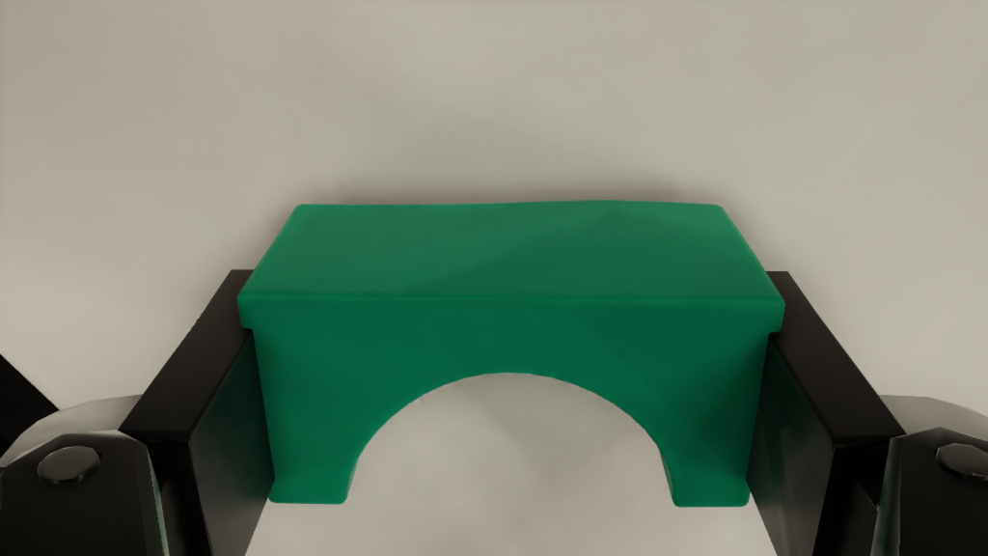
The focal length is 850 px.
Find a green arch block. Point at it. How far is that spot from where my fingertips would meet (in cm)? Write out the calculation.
Where the fingertips would meet: pixel (508, 322), depth ~ 11.8 cm
Green arch block: pixel (519, 281), depth ~ 9.6 cm
Forward = object depth - fingertip depth = 9.6 - 11.8 = -2.2 cm
Right of the fingertips ~ 0.1 cm
Down from the fingertips ~ -0.6 cm
Straight-line distance = sqrt(forward**2 + right**2 + down**2) = sqrt((-2.2)**2 + 0.1**2 + (-0.6)**2) = 2.3 cm
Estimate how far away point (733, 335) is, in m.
0.094
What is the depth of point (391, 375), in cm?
9.6
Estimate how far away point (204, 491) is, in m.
0.079
